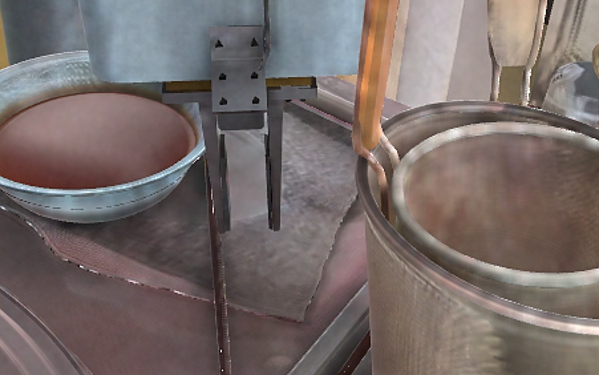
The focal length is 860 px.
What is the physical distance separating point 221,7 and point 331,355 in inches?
7.71

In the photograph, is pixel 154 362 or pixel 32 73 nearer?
pixel 154 362

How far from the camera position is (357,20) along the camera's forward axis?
446 millimetres

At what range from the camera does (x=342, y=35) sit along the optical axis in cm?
45.0

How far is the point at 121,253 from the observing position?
561 millimetres

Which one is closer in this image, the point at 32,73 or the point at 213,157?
the point at 213,157

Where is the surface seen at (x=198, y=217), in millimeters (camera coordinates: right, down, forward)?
(-69, 21, 593)

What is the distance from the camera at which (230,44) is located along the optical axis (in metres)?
0.446

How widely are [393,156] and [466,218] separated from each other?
82mm

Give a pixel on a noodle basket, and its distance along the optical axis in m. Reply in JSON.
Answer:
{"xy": [571, 257], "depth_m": 0.445}

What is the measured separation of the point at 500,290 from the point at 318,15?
178 mm

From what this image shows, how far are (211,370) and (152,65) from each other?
172 mm

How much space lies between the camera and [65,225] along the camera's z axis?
581mm

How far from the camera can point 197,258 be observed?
560 mm

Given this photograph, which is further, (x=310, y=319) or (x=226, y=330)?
(x=310, y=319)

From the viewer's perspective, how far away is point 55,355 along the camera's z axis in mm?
395

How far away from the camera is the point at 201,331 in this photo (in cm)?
51.2

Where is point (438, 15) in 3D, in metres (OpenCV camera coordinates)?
(0.237, -0.292, 1.473)
